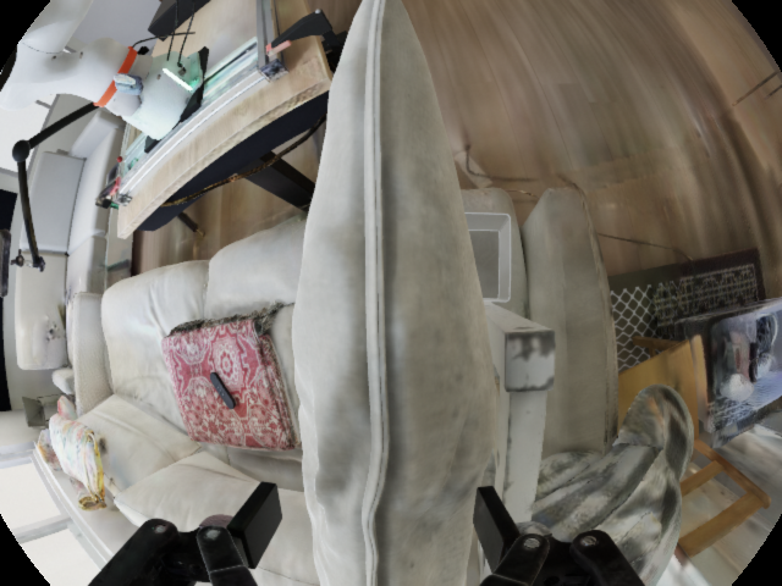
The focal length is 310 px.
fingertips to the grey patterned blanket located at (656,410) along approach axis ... 182 mm
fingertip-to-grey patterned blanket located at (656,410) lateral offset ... right: 384 mm
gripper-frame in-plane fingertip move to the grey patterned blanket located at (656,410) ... right: 384 mm; down: 68 mm
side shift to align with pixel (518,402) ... right: 73 mm
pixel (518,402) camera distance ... 144 mm
